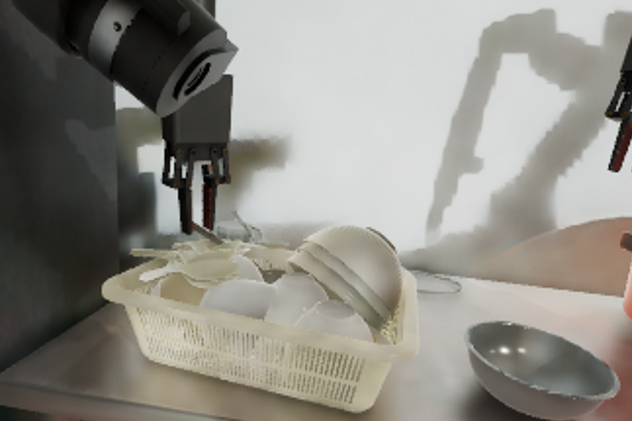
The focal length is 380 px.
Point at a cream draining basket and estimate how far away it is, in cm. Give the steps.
Pixel: (128, 282)
Edge pixels: (133, 329), (418, 343)
Size in the image = √((418 − 133)² + (343 − 329)²) = 285 px
Actual size ≈ 33.8 cm
Depth = focal length × actual size ÷ size in the image = 380 × 33.8 ÷ 285 = 45.1 cm
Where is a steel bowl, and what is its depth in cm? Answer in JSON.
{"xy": [499, 363], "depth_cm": 53.8}
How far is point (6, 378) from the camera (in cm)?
43.1
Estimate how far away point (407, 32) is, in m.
0.811
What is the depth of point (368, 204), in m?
0.915
